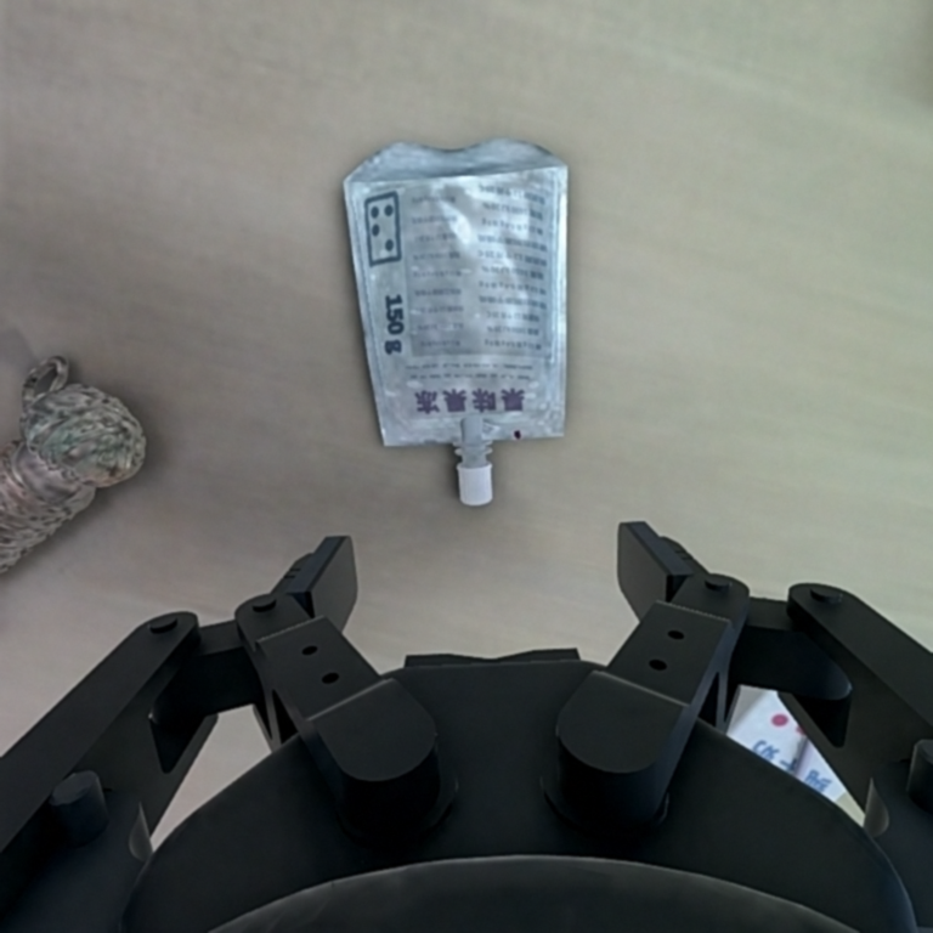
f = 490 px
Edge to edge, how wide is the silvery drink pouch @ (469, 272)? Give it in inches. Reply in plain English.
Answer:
The breadth of the silvery drink pouch @ (469, 272) is about 3 in.
